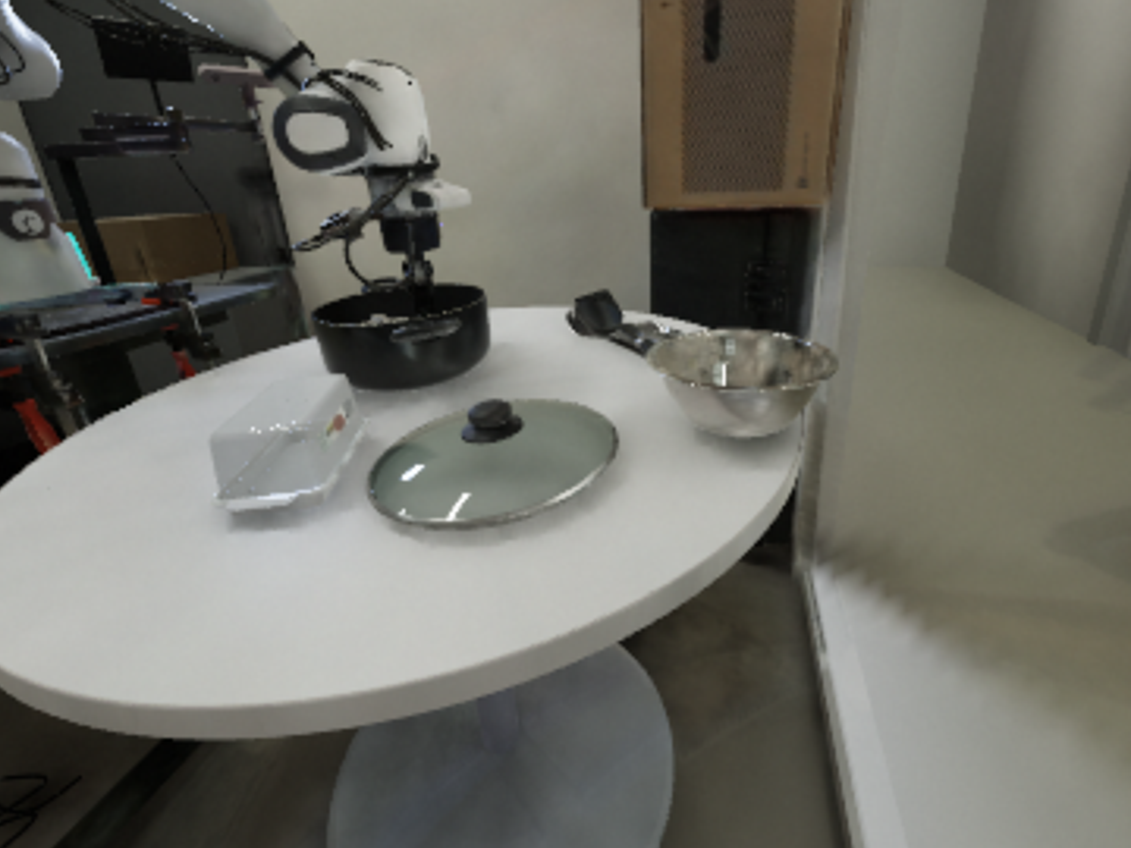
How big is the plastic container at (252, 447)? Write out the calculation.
Actual size: about 15.3 cm
Edges: (211, 449), (364, 423)
Apparent size = sqrt((364 - 211)^2 + (449 - 423)^2) = 155 px
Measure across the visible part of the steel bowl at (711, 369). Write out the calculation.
Actual size: about 14.5 cm
Edges: (666, 383), (819, 383)
Apparent size = 819 - 666 = 153 px
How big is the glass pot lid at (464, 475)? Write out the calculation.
Actual size: about 23.6 cm
Edges: (377, 511), (608, 418)
Apparent size = sqrt((608 - 377)^2 + (511 - 418)^2) = 249 px
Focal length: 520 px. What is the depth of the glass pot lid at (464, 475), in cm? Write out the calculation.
Distance from the camera = focal length * actual size / apparent size = 520 * 23.6 / 249 = 49.3 cm
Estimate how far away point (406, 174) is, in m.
0.650
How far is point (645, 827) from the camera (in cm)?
82.8
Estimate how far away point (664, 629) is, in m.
1.201
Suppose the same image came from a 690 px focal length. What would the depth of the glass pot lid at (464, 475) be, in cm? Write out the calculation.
Distance from the camera = focal length * actual size / apparent size = 690 * 23.6 / 249 = 65.4 cm
